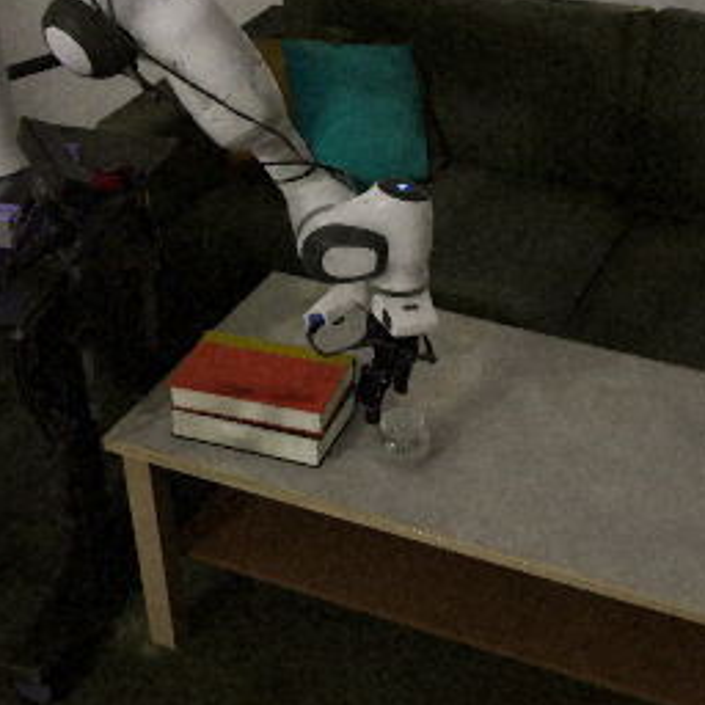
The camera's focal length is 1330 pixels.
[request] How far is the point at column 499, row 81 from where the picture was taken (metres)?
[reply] 2.74
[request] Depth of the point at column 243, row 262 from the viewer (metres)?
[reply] 2.57
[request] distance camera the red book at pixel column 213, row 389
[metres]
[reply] 1.97
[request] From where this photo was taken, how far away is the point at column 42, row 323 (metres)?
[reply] 1.92
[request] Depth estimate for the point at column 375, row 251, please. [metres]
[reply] 1.73
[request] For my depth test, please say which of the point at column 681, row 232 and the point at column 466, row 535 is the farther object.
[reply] point at column 681, row 232
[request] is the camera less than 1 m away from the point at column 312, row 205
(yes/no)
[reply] no
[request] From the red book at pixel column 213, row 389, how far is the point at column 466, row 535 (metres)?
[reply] 0.44
